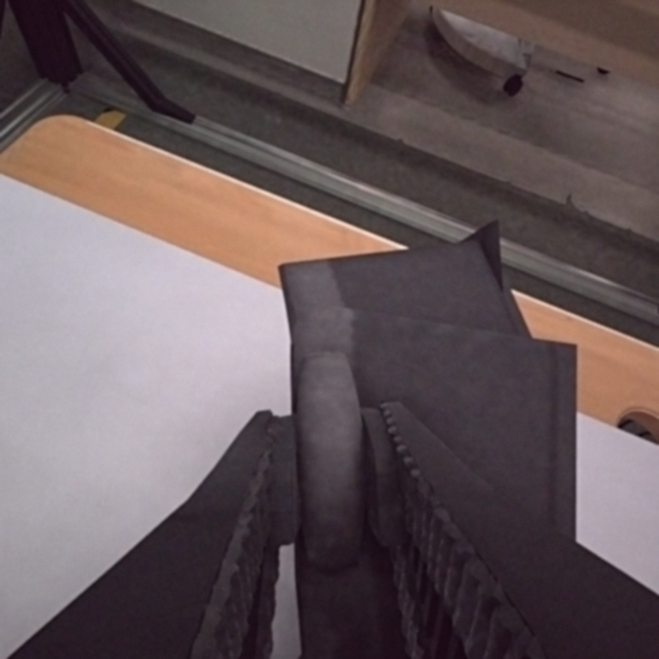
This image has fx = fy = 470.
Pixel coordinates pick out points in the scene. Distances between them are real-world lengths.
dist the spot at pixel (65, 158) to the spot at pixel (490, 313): 38.6 centimeters
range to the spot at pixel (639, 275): 127.9 centimeters
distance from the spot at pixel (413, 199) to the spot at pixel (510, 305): 121.2 centimeters
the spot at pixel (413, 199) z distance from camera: 128.3 centimeters
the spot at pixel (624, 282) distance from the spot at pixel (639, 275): 6.5 centimeters
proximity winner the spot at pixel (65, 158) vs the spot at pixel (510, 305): the spot at pixel (510, 305)
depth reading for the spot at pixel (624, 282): 125.7 centimeters
